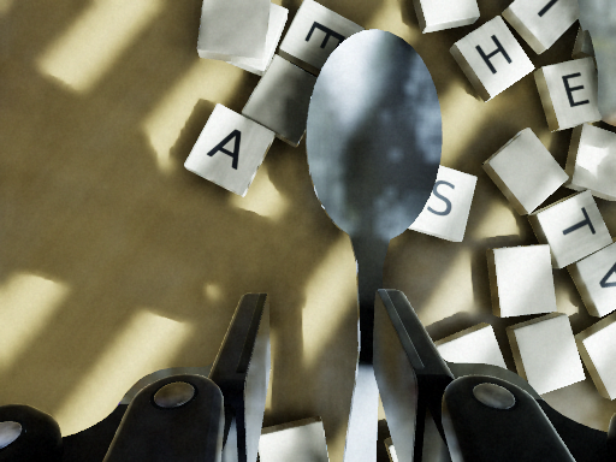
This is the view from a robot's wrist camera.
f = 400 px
[request] What's the camera's distance to the metal spoon located at (386, 148)? Give it in mm.
[reply] 117 mm.
[request] Report the depth value at pixel (509, 55). Give it in mm.
[reply] 121 mm.
[request] Roughly how far is pixel (135, 6) from the metal spoon located at (386, 148) in the actual scene? Give it in mm.
[reply] 83 mm.
